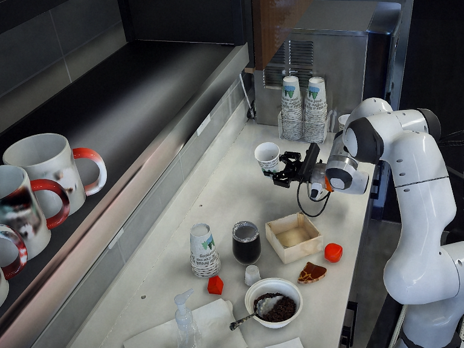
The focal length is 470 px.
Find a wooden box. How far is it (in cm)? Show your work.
Position in the image: (304, 236)
Edges: (271, 245), (317, 228)
Size in pixels = √((317 - 271)² + (245 - 228)²) = 49 px
True size ≈ 15.3 cm
Depth = focal length · true size / size in pixels = 470 · 15.3 / 49 = 146.8 cm
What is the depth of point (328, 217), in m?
1.581
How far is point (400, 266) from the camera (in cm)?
94.5
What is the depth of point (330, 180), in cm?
147.5
